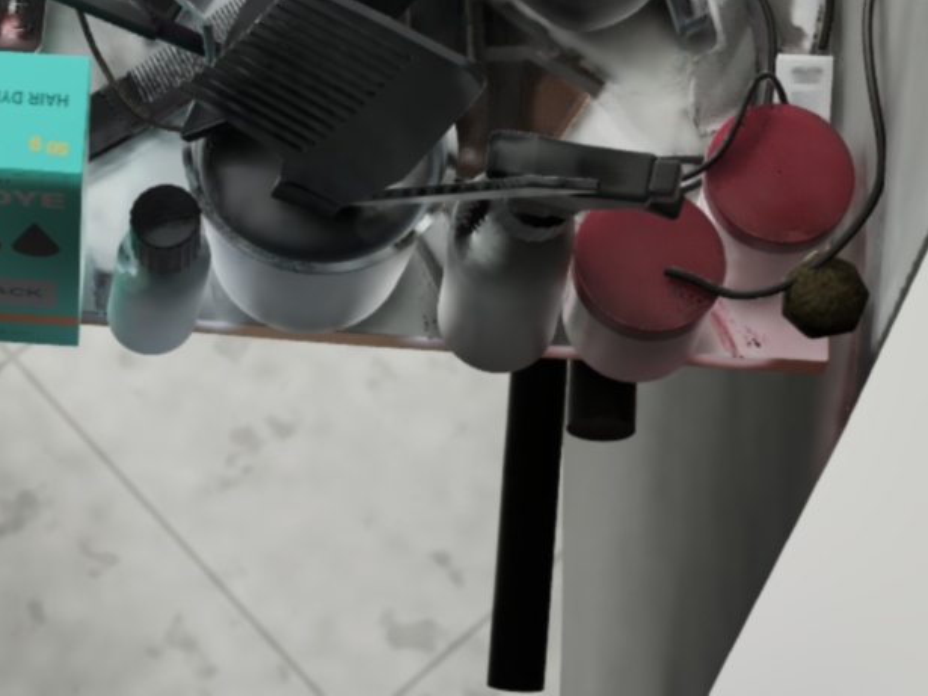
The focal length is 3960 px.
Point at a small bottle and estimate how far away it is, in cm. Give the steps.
Pixel: (151, 267)
Edges: (116, 260), (206, 280)
Size in pixels = √((206 - 116)² + (280 - 260)²) = 92 px
Actual size ≈ 3.4 cm
Depth = focal length × actual size / size in pixels = 3960 × 3.4 / 92 = 146.3 cm
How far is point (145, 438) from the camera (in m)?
2.544
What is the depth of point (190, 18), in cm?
155.7
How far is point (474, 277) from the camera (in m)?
1.422
